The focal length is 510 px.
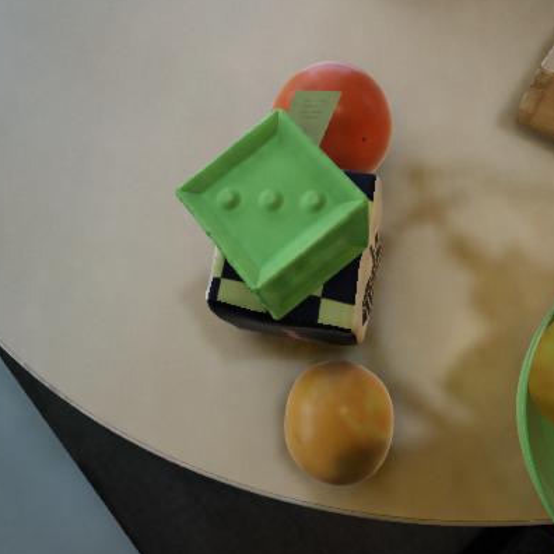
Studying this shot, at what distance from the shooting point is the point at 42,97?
0.39 metres

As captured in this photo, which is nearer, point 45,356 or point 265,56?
point 45,356

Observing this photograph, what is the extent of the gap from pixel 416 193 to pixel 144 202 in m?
0.18

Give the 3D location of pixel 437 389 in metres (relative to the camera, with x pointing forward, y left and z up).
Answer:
(0.286, -0.092, -0.065)

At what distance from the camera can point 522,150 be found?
31.1 centimetres

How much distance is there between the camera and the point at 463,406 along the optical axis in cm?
28.1

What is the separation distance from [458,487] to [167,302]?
204mm

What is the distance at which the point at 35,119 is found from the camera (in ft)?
1.26

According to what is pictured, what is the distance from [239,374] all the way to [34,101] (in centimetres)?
26.1

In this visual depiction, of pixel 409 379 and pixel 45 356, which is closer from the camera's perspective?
pixel 409 379

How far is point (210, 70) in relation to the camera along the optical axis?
0.37 metres

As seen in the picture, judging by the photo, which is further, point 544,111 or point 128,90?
point 128,90

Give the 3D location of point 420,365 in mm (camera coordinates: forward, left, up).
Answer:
(291, -83, -52)

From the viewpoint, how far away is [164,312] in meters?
0.33

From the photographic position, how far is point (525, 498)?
10.41 inches

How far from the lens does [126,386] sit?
0.32 m

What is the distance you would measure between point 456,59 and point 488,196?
100 mm
